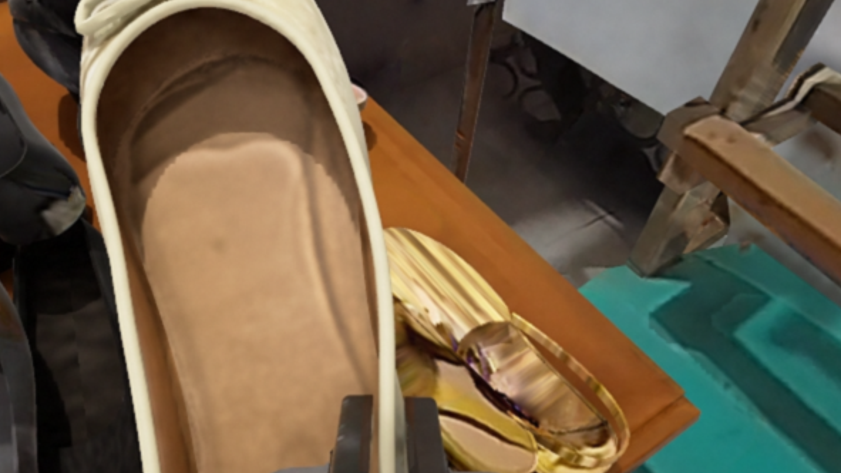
What depth would a depth sensor at the camera report for the wooden rack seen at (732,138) in centimetres?
~46.3 cm
What depth would a depth sensor at the camera report for the black flat seen at (7,191) in centimetres?
~36.6 cm
Would the jaws have to travel up or down in the wrist-cam image to be aimed directly at the wooden rack?
up
How far across, left or right, is the black flat seen at (7,191) from the jaws in centimetres?
20.9 cm left
Check: the wooden rack lies to the left of the end effector? Reply YES or NO.
NO
